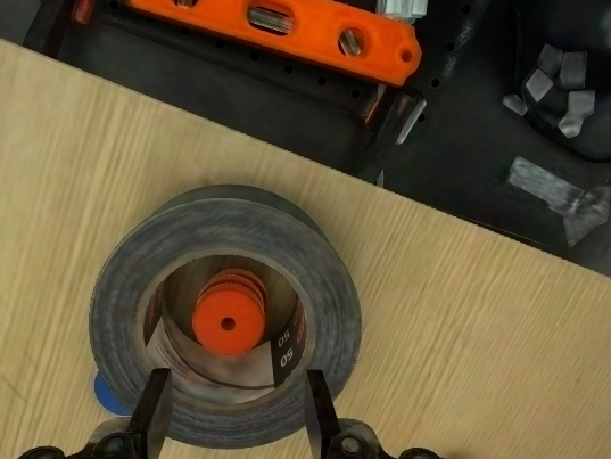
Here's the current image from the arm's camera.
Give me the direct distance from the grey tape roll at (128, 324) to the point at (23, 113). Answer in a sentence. Measured point to point, the grey tape roll at (128, 324) and the point at (23, 113) are 125 mm apart.
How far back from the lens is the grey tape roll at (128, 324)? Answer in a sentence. The depth of the grey tape roll at (128, 324) is 173 mm.
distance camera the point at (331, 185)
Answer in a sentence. The distance between the camera and the point at (331, 185) comes out to 219 mm.
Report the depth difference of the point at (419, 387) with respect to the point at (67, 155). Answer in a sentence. The point at (419, 387) is more remote from the camera than the point at (67, 155) by 63 mm.
